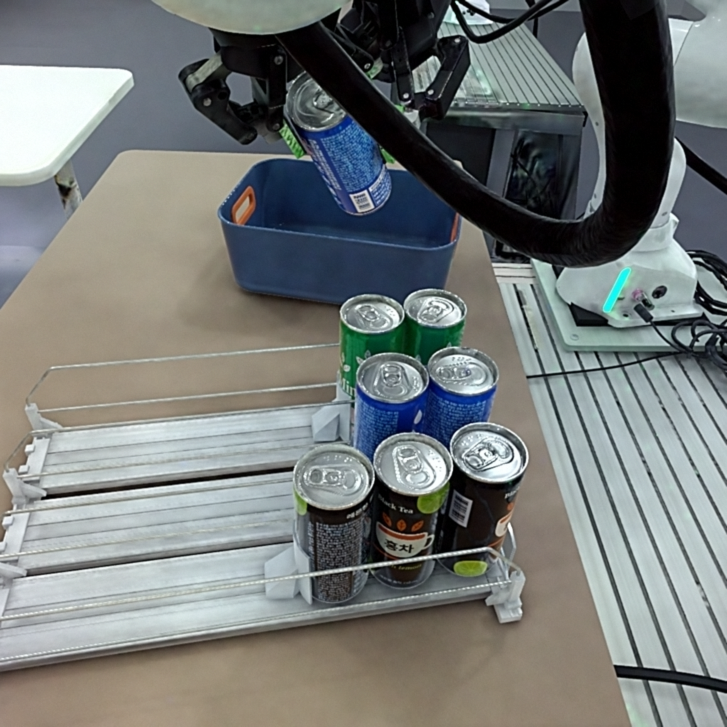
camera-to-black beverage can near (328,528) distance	388 mm
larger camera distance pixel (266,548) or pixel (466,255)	pixel (466,255)
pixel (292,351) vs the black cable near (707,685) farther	pixel (292,351)
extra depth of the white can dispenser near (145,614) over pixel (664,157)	250 mm
